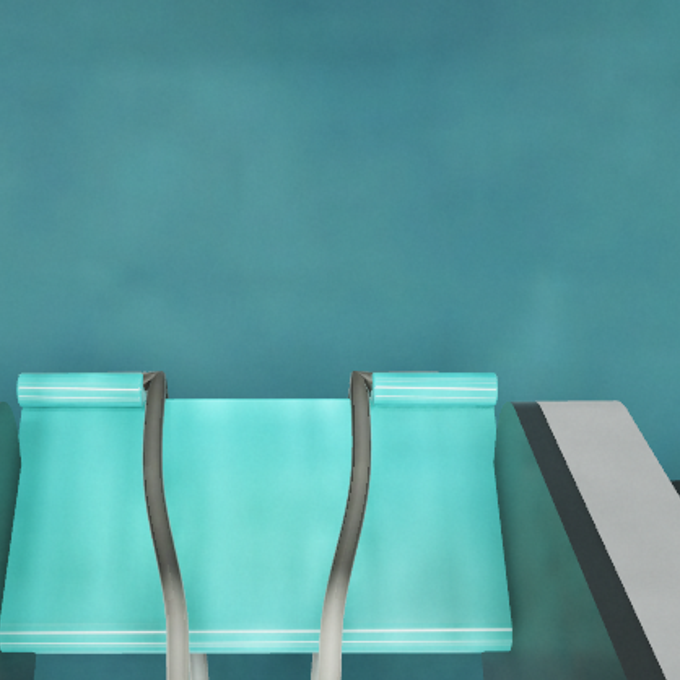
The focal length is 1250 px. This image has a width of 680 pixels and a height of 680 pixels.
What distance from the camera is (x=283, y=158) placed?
0.400ft

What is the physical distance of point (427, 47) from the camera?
12.1cm

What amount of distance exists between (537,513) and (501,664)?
0.015 metres

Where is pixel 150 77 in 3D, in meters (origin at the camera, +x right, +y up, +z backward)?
(-0.018, 0.025, -0.120)

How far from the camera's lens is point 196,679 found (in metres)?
0.086

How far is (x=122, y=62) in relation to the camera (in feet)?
0.394

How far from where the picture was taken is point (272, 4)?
12.0 cm

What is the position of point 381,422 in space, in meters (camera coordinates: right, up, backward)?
(0.003, -0.005, -0.082)

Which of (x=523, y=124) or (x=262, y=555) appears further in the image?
(x=523, y=124)

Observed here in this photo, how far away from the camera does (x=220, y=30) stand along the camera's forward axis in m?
0.120

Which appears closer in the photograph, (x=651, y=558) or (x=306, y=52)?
(x=651, y=558)

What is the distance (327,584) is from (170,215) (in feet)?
0.191

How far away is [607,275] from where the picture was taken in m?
0.125

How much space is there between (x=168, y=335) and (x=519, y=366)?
35mm

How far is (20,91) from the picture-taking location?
0.120 metres

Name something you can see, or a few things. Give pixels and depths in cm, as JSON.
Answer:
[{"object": "teal binder clip", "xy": [134, 568], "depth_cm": 7.6}]

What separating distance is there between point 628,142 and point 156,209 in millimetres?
46
